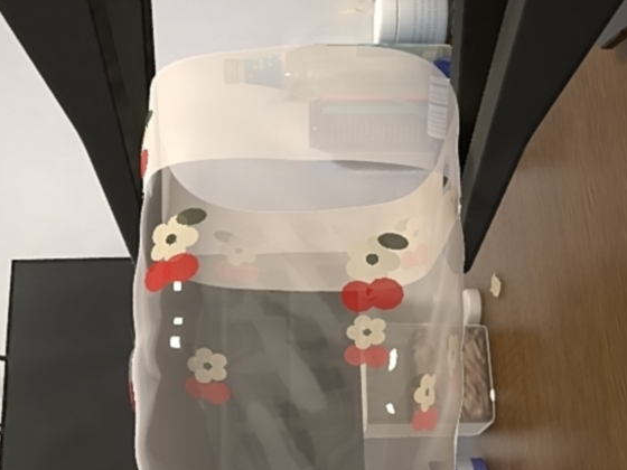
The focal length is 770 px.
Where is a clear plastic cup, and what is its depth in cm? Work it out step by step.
Position in the image: (329, 180)
Edges: (134, 320), (464, 326)
Size in pixels = sqrt((464 - 134)^2 + (326 - 320)^2) = 330 px
Actual size ≈ 5.8 cm
Distance = focal length * actual size / size in pixels = 770 * 5.8 / 330 = 13.5 cm
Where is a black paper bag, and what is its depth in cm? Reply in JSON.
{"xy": [52, 357], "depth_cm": 69.3}
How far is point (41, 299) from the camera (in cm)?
70.4
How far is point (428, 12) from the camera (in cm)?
89.8
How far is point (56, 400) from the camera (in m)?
0.686
